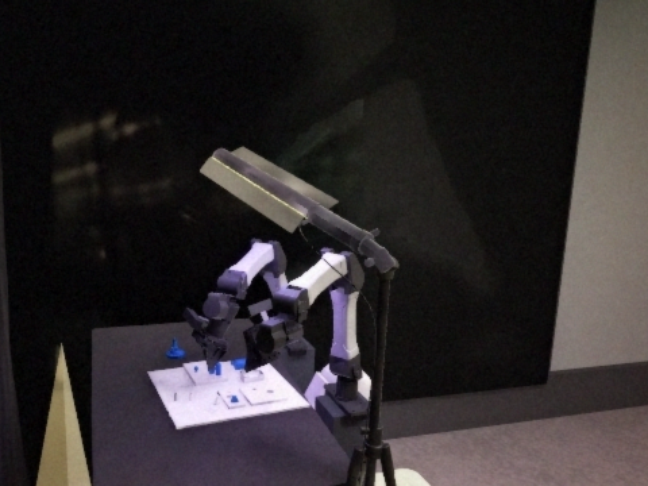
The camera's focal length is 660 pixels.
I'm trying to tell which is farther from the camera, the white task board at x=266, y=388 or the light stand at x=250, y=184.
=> the white task board
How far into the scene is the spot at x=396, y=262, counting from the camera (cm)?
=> 138 cm
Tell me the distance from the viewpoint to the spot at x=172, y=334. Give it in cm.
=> 242 cm
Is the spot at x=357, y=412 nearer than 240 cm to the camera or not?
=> yes
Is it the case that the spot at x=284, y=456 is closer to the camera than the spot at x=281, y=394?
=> yes
